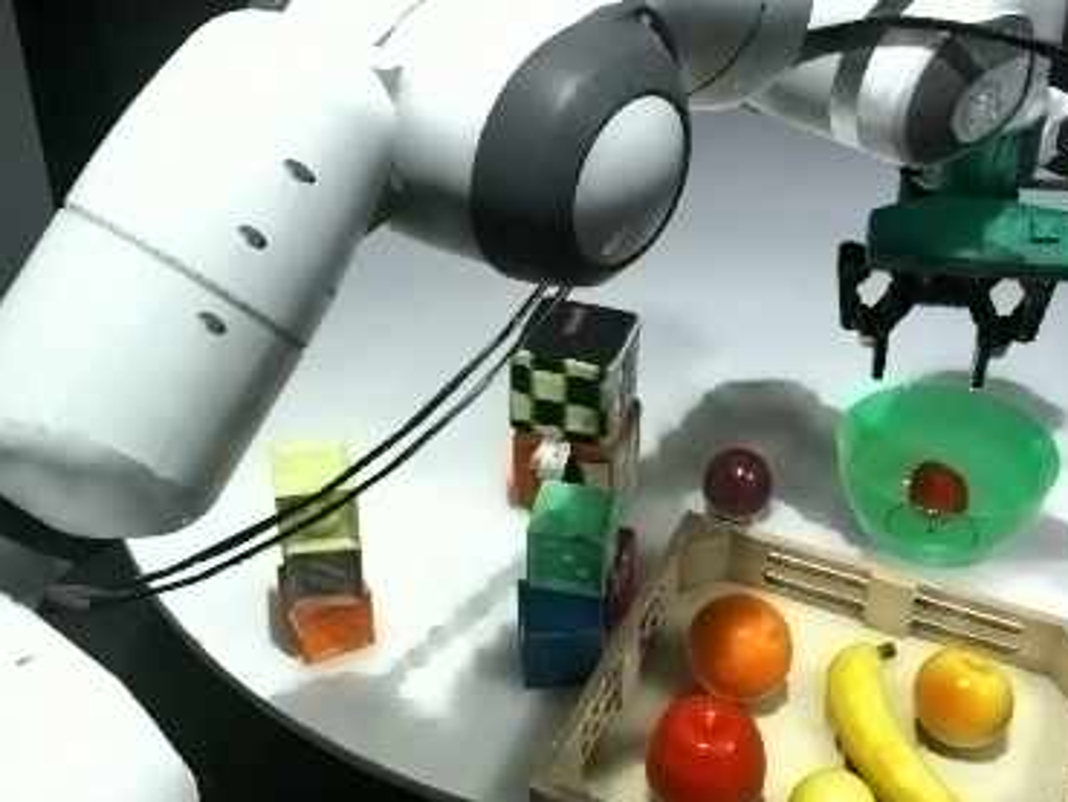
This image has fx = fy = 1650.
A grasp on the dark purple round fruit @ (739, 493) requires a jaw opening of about 5.2 cm.
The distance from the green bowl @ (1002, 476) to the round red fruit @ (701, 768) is 40.1 cm.
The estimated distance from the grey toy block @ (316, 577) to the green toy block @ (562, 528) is 17.1 cm.
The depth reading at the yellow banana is 102.4 cm.
